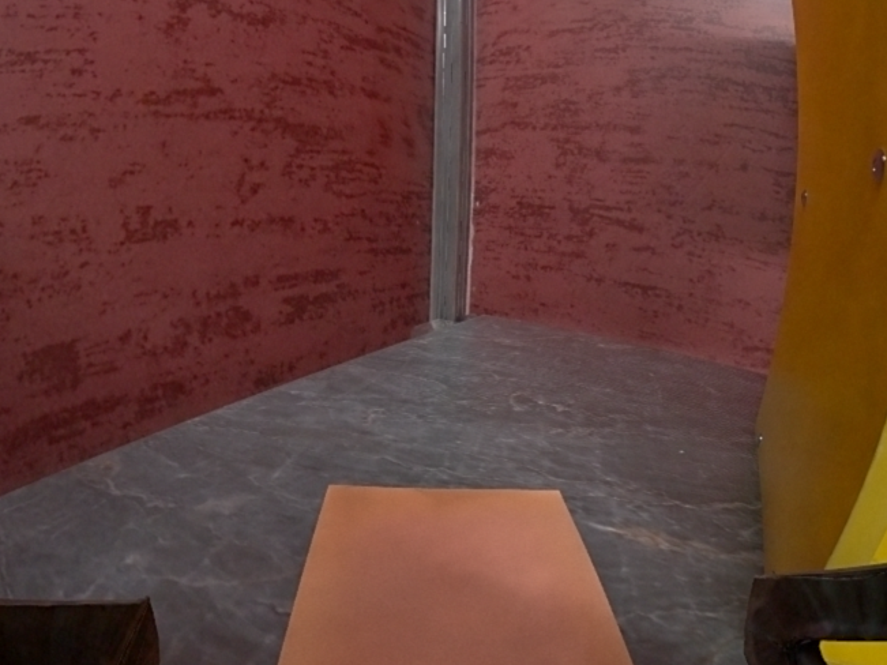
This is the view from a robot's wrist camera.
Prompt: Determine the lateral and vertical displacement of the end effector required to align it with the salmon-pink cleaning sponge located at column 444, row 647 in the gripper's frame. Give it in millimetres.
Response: left by 2 millimetres, then down by 14 millimetres

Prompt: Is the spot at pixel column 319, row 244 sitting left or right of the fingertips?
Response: left

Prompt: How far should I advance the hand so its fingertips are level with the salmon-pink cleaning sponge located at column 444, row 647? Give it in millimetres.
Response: 27 millimetres

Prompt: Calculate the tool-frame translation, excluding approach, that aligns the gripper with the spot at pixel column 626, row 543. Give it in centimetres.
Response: right by 7.1 centimetres, then down by 2.0 centimetres

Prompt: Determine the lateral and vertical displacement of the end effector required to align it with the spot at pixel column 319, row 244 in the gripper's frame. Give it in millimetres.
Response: left by 84 millimetres, then up by 153 millimetres

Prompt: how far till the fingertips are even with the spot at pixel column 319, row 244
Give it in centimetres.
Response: 33.6 centimetres

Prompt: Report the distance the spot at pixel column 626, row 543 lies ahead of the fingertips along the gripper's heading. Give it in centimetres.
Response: 10.1 centimetres

